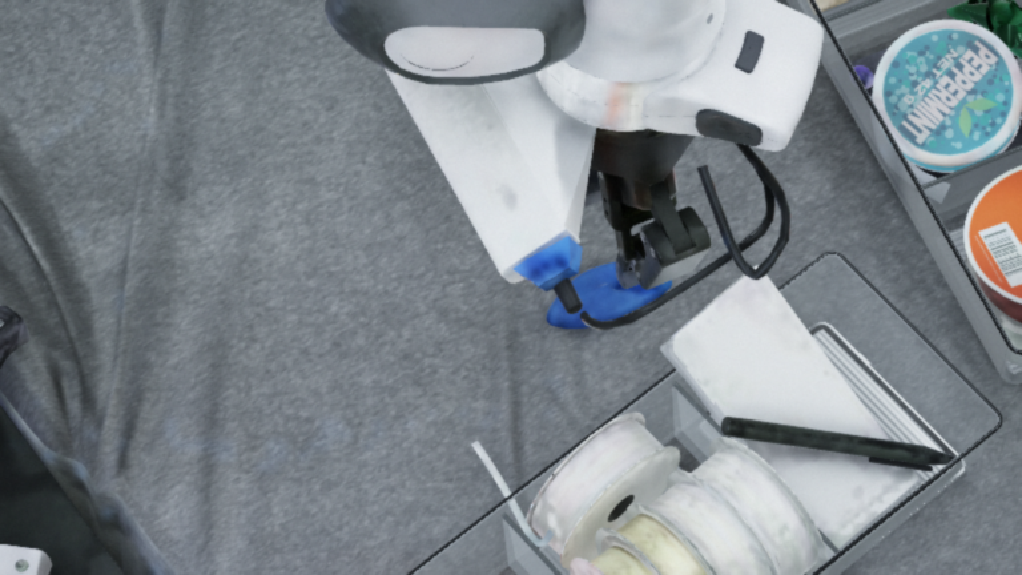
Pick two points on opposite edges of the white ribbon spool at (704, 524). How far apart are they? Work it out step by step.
Actual size ≈ 6.7 cm
Opposite edges: (660, 497), (775, 568)
Size in the image = √((775 - 660)² + (568 - 497)²) = 135 px
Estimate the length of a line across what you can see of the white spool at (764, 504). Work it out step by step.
Actual size ≈ 2.7 cm
Opposite edges: (745, 521), (787, 485)
Size in the image = √((787 - 745)² + (521 - 485)²) = 55 px
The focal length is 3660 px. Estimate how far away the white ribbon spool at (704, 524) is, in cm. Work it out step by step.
Depth = focal length × actual size / size in the image = 3660 × 6.7 / 135 = 181.6 cm
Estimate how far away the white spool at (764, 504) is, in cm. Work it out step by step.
Depth = focal length × actual size / size in the image = 3660 × 2.7 / 55 = 179.7 cm
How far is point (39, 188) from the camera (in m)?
1.929
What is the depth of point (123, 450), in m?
1.854
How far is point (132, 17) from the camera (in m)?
1.976
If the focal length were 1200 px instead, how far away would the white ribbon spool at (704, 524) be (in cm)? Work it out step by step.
Depth = focal length × actual size / size in the image = 1200 × 6.7 / 135 = 59.6 cm
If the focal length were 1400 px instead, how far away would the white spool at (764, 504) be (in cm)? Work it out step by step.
Depth = focal length × actual size / size in the image = 1400 × 2.7 / 55 = 68.7 cm
